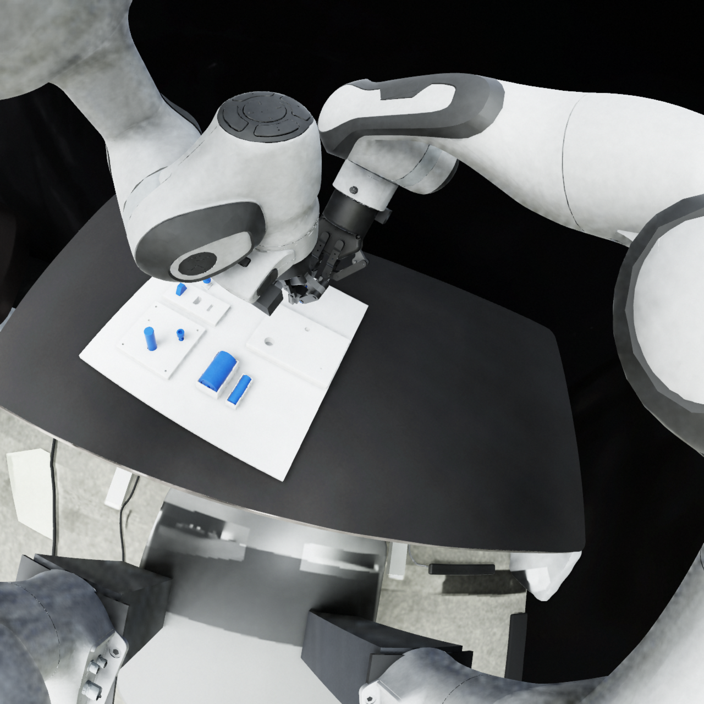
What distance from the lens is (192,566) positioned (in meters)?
0.76

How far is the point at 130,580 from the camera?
46.4cm

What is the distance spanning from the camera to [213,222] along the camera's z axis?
23.9 centimetres

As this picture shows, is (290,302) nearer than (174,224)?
No

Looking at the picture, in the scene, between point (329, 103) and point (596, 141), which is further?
point (329, 103)

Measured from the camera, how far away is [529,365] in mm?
804

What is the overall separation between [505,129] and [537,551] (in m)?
0.68

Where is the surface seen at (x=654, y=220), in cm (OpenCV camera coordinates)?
(12.0, -5.2, 10.3)

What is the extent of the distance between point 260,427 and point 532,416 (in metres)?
0.56

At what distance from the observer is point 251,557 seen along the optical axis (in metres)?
0.83

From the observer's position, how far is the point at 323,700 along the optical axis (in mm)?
646

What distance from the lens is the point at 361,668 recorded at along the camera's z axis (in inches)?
16.35

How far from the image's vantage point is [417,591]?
1162 millimetres

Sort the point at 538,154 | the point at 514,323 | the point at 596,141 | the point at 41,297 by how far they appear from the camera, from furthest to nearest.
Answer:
the point at 514,323
the point at 41,297
the point at 538,154
the point at 596,141

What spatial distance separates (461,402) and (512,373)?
183mm

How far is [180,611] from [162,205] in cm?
93.4

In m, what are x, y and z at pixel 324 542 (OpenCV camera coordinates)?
(-0.076, 0.524, 0.909)
